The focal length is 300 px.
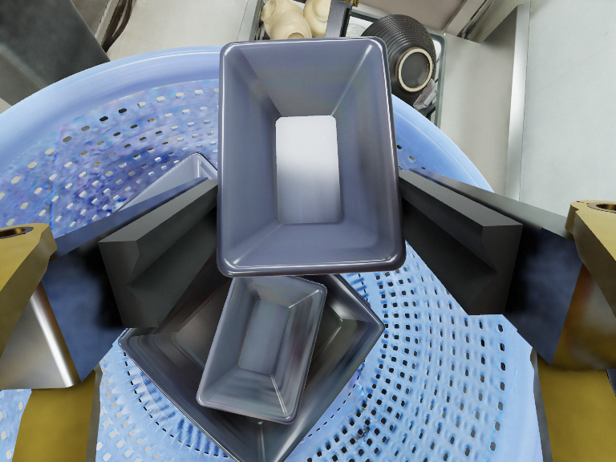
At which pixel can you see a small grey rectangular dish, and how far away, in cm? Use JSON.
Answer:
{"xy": [245, 367], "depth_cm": 21.5}

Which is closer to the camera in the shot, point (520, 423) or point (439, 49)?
point (520, 423)

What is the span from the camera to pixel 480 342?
0.233 m

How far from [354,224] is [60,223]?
0.744 ft

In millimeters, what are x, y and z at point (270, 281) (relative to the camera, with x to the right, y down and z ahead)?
(-27, 37, 214)

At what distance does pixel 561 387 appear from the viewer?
4.7 centimetres

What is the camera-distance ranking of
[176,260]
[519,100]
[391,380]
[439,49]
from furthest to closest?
[439,49]
[519,100]
[391,380]
[176,260]

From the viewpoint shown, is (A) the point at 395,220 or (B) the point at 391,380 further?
(B) the point at 391,380

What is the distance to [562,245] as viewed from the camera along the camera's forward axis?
0.047 m

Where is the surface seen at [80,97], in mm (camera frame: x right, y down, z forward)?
(-135, -79, 176)

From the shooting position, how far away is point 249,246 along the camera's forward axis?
0.112m

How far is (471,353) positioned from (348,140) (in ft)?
0.682

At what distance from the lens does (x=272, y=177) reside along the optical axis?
0.421 ft

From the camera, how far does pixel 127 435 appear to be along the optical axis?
253 millimetres

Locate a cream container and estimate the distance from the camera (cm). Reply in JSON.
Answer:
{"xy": [270, 8], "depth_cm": 70.7}

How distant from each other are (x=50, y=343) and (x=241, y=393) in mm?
177

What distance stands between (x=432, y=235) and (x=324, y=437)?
0.273 metres

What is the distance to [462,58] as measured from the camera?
873mm

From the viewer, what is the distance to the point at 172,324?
0.232 meters
